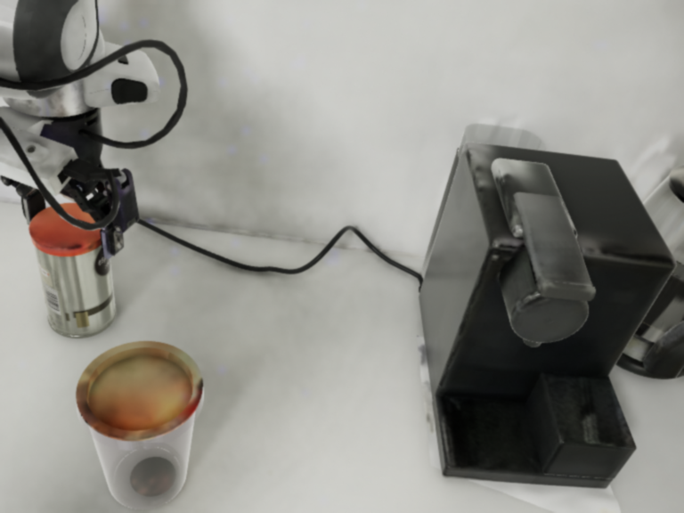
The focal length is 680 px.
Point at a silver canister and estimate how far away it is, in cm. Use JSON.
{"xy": [85, 300], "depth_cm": 72.5}
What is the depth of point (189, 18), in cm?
74.3
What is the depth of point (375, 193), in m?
0.885
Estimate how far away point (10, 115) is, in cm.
56.5
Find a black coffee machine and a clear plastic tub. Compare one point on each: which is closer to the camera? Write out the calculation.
Black coffee machine: at (539, 349), depth ≈ 69.0 cm
Clear plastic tub: at (153, 475), depth ≈ 57.5 cm
Compare the depths: 57.5 < 69.0
Answer: clear plastic tub
